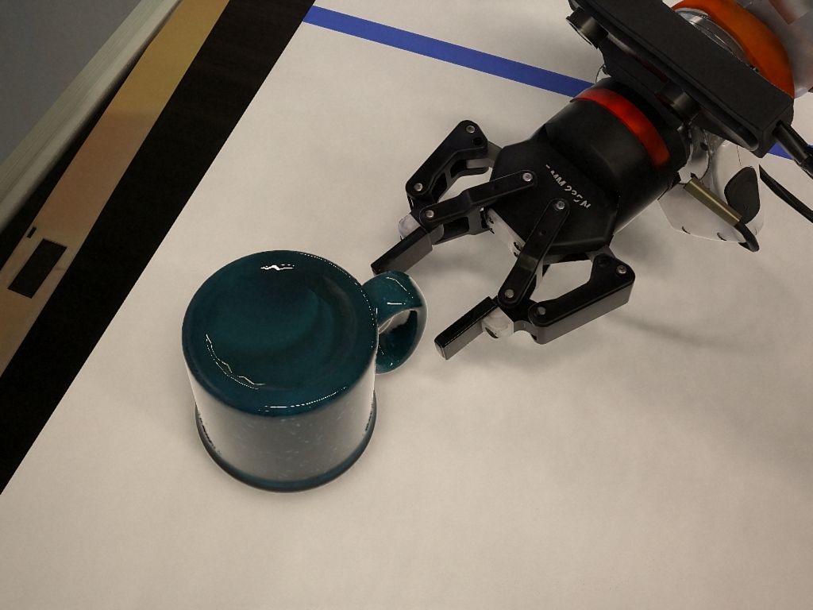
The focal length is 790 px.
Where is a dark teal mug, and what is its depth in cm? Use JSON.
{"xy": [309, 423], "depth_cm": 37.3}
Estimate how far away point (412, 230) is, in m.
0.443
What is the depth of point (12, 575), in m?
0.397
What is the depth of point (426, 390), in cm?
47.6
